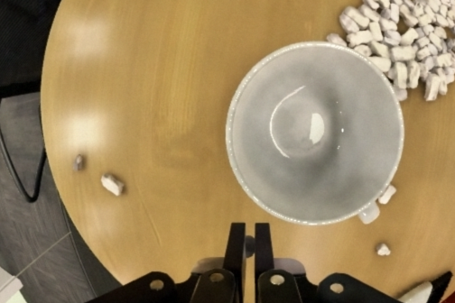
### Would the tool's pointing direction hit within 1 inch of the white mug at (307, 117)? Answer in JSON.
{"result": false}

